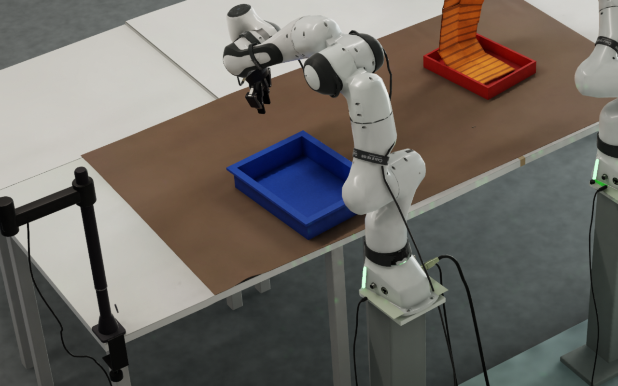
| depth to the box located at (507, 81) (m) | 4.9 |
| the tub located at (292, 166) distance from lens (m) | 4.6 |
| distance from camera to the point at (322, 10) (m) | 5.4 |
